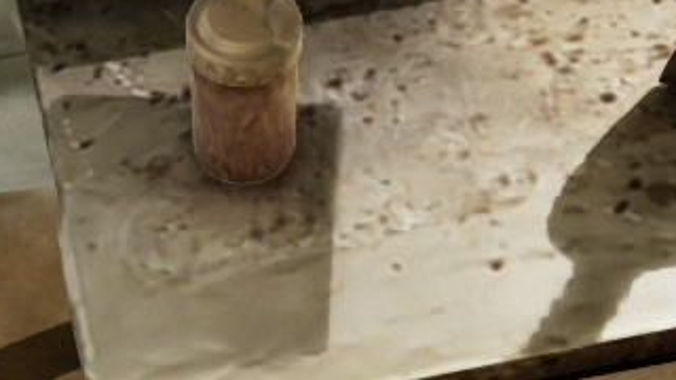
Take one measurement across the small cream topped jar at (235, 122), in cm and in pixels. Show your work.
Actual size ≈ 4.4 cm
Endpoints: (192, 122), (295, 122)
Size in the image = 295 - 192 = 103 px
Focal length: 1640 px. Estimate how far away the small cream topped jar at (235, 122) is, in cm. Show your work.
Depth = focal length * actual size / size in the image = 1640 * 4.4 / 103 = 70.1 cm
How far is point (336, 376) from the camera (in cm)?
66.6
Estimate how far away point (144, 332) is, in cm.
68.4
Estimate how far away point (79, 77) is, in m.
0.76
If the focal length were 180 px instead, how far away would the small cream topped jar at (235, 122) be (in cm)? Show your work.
Depth = focal length * actual size / size in the image = 180 * 4.4 / 103 = 7.7 cm
